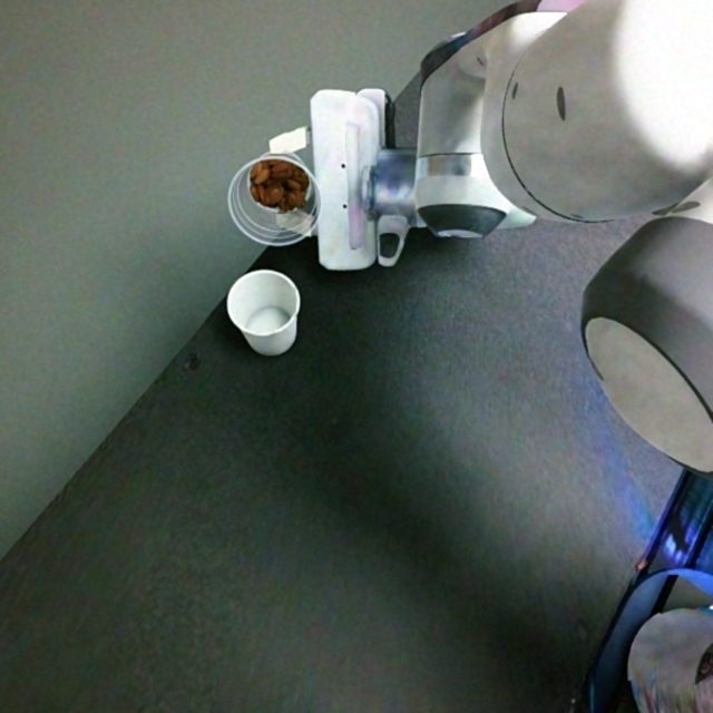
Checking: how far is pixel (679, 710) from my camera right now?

It's roughly 54.1 cm from the lens.

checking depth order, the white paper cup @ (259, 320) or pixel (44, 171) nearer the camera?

The nearer one is the white paper cup @ (259, 320).

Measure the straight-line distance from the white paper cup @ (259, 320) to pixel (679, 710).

Around 60.6 cm, point to point.

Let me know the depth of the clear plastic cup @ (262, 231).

66.1 cm or so.

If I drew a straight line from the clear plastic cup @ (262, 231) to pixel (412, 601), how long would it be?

Around 44.7 cm.

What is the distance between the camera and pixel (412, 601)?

Around 65.3 cm.

